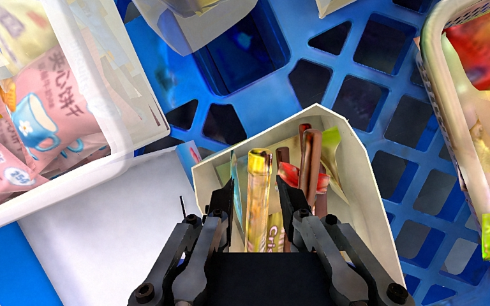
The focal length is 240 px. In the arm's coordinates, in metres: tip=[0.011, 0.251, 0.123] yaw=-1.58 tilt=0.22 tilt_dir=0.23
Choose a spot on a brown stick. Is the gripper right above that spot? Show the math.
Brown stick: at (308, 153)
Where the gripper would land: (256, 162)
Error right in the image: about 0.048 m
Error up in the image: about 0.013 m
Image right, in the arm's axes = (cos(yaw), sin(yaw)) = (cos(-1.58), sin(-1.58)) = (-0.009, -1.000)
Image up, in the arm's axes = (-sin(yaw), cos(yaw)) = (1.000, -0.009)
Move = error right * image right + error up * image up = 0.048 * (-0.009, -1.000) + 0.013 * (1.000, -0.009) = (0.013, -0.048) m
Target = tip + move = (0.011, 0.251) + (0.013, -0.048) = (0.024, 0.203) m
Distance to move = sqrt(0.013^2 + (-0.048)^2) = 0.050 m
Lined up (within 0.02 m)? 0.050 >= 0.02, so no
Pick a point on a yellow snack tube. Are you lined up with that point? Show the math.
Yellow snack tube: at (253, 234)
Where the gripper would land: (256, 162)
Error right in the image: about -0.002 m
Error up in the image: about -0.080 m
Image right, in the arm's axes = (cos(yaw), sin(yaw)) = (cos(-1.58), sin(-1.58)) = (-0.009, -1.000)
Image up, in the arm's axes = (-sin(yaw), cos(yaw)) = (1.000, -0.009)
Move = error right * image right + error up * image up = -0.002 * (-0.009, -1.000) + (-0.080) * (1.000, -0.009) = (-0.080, 0.003) m
Target = tip + move = (0.011, 0.251) + (-0.080, 0.003) = (-0.069, 0.254) m
Distance to move = sqrt((-0.080)^2 + 0.003^2) = 0.080 m
Lined up (within 0.02 m)? 0.080 >= 0.02, so no
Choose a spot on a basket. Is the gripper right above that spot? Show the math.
Basket: at (444, 112)
Where the gripper would land: (256, 162)
Error right in the image: about 0.159 m
Error up in the image: about 0.050 m
Image right, in the arm's axes = (cos(yaw), sin(yaw)) = (cos(-1.58), sin(-1.58)) = (-0.009, -1.000)
Image up, in the arm's axes = (-sin(yaw), cos(yaw)) = (1.000, -0.009)
Move = error right * image right + error up * image up = 0.159 * (-0.009, -1.000) + 0.050 * (1.000, -0.009) = (0.049, -0.159) m
Target = tip + move = (0.011, 0.251) + (0.049, -0.159) = (0.060, 0.092) m
Distance to move = sqrt(0.049^2 + (-0.159)^2) = 0.166 m
Lined up (within 0.02 m)? 0.166 >= 0.02, so no
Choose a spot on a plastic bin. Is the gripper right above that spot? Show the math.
Plastic bin: at (104, 35)
Where the gripper would land: (256, 162)
Error right in the image: about -0.126 m
Error up in the image: about 0.114 m
Image right, in the arm's axes = (cos(yaw), sin(yaw)) = (cos(-1.58), sin(-1.58)) = (-0.009, -1.000)
Image up, in the arm's axes = (-sin(yaw), cos(yaw)) = (1.000, -0.009)
Move = error right * image right + error up * image up = -0.126 * (-0.009, -1.000) + 0.114 * (1.000, -0.009) = (0.115, 0.125) m
Target = tip + move = (0.011, 0.251) + (0.115, 0.125) = (0.126, 0.376) m
Distance to move = sqrt(0.115^2 + 0.125^2) = 0.170 m
Lined up (within 0.02 m)? 0.170 >= 0.02, so no
